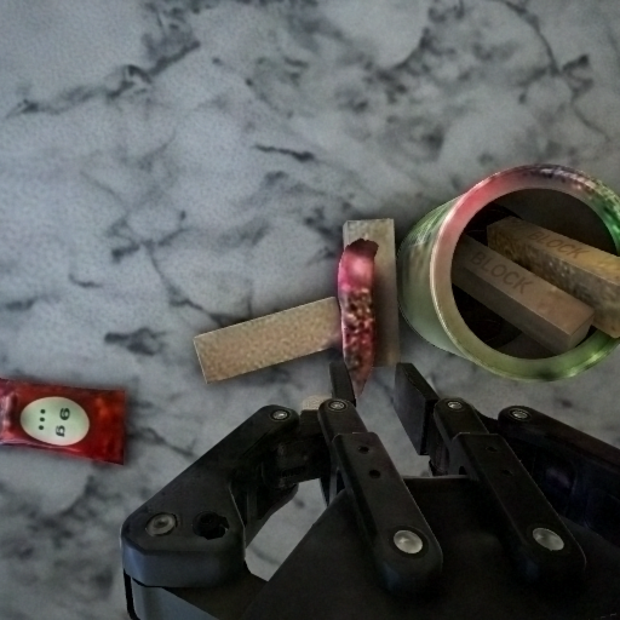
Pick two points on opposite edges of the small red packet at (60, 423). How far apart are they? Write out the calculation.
Real size ≈ 3.3 cm
Edge pixels: (58, 451), (65, 386)
Size in pixels = √((65 - 58)² + (451 - 386)²) = 65 px
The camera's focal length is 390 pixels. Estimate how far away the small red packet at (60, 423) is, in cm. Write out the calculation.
Depth = focal length × real size / size in pixels = 390 × 3.3 / 65 = 19.8 cm
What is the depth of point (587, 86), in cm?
21.7
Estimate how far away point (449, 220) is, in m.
0.154
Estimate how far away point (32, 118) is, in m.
0.202
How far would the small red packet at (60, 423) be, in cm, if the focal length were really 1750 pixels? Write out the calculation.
Depth = focal length × real size / size in pixels = 1750 × 3.3 / 65 = 88.8 cm
